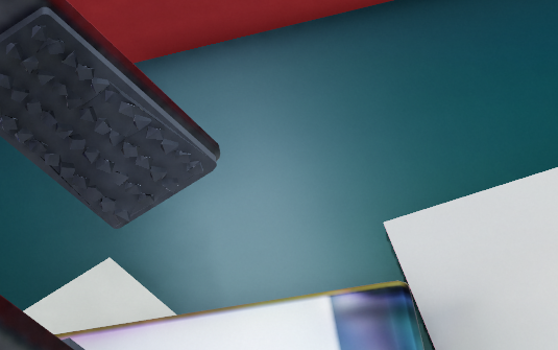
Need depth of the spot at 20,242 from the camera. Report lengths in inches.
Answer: 18 inches.
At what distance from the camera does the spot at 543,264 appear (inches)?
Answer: 17 inches.
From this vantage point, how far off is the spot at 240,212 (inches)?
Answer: 18 inches.
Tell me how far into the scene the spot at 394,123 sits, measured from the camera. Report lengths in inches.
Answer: 18 inches.
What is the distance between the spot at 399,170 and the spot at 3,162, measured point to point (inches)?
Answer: 3 inches.
